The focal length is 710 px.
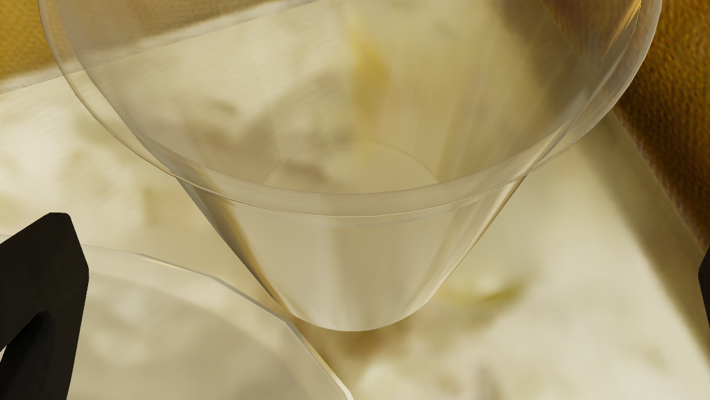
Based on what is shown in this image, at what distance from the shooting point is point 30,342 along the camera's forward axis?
10.2 cm

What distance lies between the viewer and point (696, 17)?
0.185 m

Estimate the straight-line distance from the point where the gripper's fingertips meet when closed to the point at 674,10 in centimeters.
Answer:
12.7

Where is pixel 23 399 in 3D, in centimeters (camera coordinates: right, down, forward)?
(-4.6, 2.7, 9.8)

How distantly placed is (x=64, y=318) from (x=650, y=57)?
176mm

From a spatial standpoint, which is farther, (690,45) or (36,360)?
(690,45)

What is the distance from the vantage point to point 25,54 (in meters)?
0.230

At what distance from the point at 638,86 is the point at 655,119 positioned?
0.011m

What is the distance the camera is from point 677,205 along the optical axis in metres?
0.221

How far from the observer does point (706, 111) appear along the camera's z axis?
193 mm

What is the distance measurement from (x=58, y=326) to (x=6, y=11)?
0.145 m

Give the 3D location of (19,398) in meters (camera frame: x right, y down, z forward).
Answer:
(-0.046, 0.027, 0.098)

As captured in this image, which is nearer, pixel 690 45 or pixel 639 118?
pixel 690 45

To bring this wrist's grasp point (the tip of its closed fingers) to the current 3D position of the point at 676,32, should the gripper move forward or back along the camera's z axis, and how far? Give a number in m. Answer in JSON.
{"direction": "forward", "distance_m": 0.082}

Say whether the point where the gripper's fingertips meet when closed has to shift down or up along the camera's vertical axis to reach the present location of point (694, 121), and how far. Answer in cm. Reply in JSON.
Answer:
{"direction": "up", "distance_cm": 2.9}

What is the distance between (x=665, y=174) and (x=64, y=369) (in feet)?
0.604

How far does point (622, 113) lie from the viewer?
23.3 centimetres

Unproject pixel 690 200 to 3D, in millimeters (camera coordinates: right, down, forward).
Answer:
(101, 0, 213)

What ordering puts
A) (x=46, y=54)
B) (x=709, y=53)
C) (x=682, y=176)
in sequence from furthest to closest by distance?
(x=46, y=54), (x=682, y=176), (x=709, y=53)

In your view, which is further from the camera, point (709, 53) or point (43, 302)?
point (709, 53)

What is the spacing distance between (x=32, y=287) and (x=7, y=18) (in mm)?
150

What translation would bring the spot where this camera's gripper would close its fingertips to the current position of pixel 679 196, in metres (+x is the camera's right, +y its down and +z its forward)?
(0.093, -0.008, 0.106)

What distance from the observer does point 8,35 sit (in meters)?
0.221

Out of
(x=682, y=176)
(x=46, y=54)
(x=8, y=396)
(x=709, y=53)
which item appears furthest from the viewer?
(x=46, y=54)

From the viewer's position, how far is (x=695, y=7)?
0.605 ft

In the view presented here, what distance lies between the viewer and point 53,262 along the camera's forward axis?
102 millimetres
